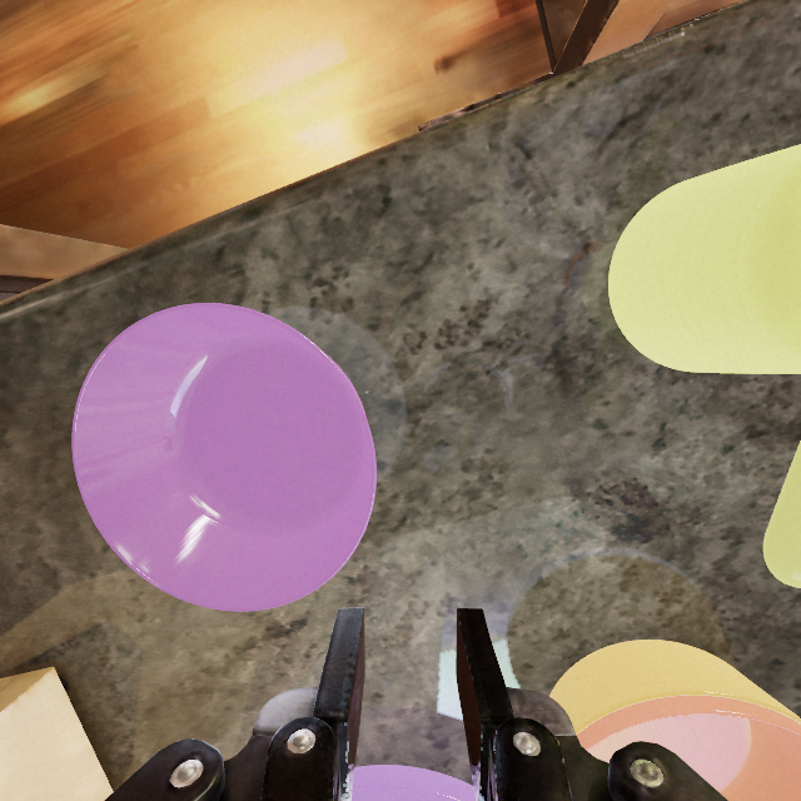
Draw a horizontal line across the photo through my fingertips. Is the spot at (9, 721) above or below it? In the photo, the spot at (9, 721) is below the fingertips.
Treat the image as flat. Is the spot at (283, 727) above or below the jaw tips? The spot at (283, 727) appears below the jaw tips in the image.
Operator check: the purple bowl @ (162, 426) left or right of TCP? Left, I think.
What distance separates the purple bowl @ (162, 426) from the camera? Maybe 21.8cm.
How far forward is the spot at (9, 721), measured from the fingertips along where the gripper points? Approx. 8.3cm.
